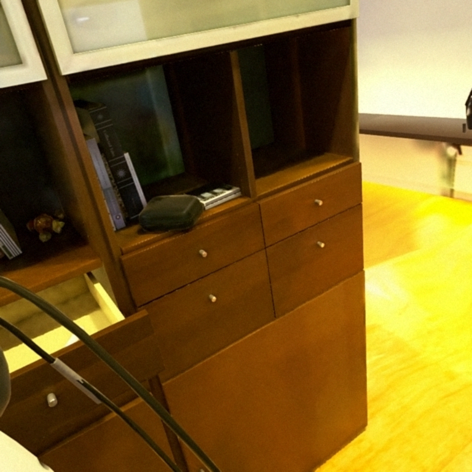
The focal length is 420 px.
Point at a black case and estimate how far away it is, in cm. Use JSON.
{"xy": [183, 212], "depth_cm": 88.4}
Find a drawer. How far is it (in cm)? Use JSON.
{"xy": [204, 324], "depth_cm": 102.0}
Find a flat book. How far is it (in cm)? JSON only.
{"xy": [204, 196], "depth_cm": 101.7}
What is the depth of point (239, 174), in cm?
101.0
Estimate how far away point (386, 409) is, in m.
1.692
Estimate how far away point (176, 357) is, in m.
1.005
